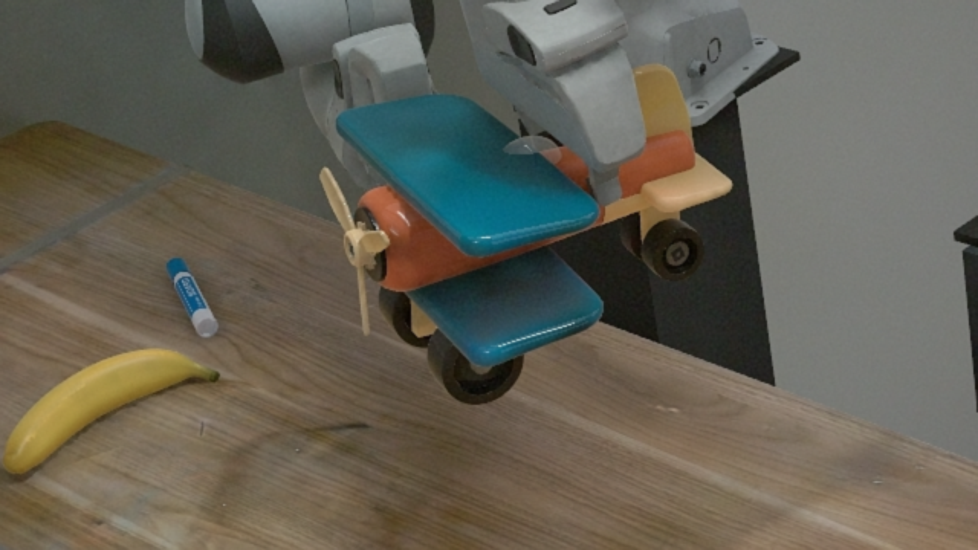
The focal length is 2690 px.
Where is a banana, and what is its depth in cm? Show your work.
Position in the image: (29, 448)
Edge pixels: (6, 443), (187, 357)
Span in pixels = √((187 - 6)² + (443 - 357)²) = 200 px
Physical span ≈ 16.2 cm
Distance from the camera = focal length · physical span / span in pixels = 2690 · 16.2 / 200 = 217.9 cm
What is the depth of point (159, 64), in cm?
269.5
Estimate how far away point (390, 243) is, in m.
1.761
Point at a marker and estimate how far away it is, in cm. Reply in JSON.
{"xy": [200, 307], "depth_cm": 217.6}
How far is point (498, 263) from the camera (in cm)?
181.1
